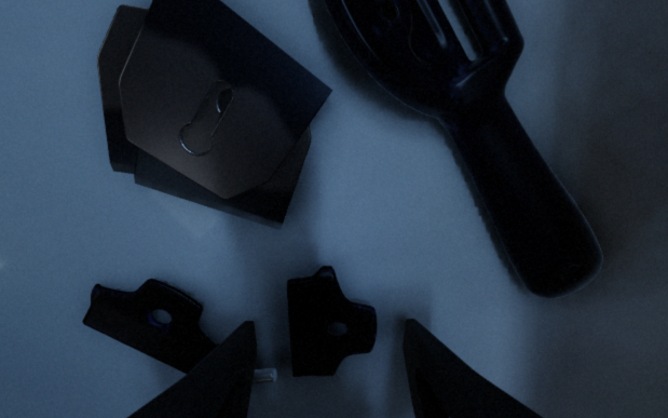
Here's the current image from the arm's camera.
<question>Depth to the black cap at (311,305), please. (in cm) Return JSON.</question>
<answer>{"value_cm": 10}</answer>
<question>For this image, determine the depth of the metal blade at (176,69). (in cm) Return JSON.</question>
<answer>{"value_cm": 8}</answer>
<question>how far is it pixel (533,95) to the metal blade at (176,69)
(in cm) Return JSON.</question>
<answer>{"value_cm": 9}</answer>
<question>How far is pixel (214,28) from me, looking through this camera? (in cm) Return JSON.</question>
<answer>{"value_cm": 7}</answer>
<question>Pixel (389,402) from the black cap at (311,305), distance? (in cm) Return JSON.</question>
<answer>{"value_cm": 7}</answer>
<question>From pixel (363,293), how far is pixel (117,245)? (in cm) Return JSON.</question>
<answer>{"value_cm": 8}</answer>
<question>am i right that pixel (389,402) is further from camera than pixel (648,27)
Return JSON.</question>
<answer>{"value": true}</answer>
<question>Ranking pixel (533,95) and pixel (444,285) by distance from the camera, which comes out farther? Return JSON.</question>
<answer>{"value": "pixel (444,285)"}</answer>
